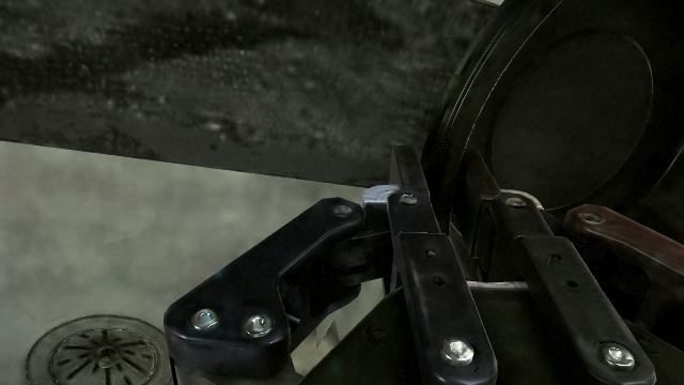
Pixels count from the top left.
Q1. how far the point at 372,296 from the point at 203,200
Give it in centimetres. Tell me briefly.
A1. Looks like 18.2 cm.

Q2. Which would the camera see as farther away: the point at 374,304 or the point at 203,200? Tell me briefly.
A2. The point at 374,304, I'd say.

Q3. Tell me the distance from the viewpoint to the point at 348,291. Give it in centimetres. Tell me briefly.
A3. About 13.0 cm.

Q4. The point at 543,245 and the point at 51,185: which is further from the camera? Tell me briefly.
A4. Looks like the point at 51,185.

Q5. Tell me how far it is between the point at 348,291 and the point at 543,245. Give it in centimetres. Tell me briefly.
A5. About 5.1 cm, straight-line.

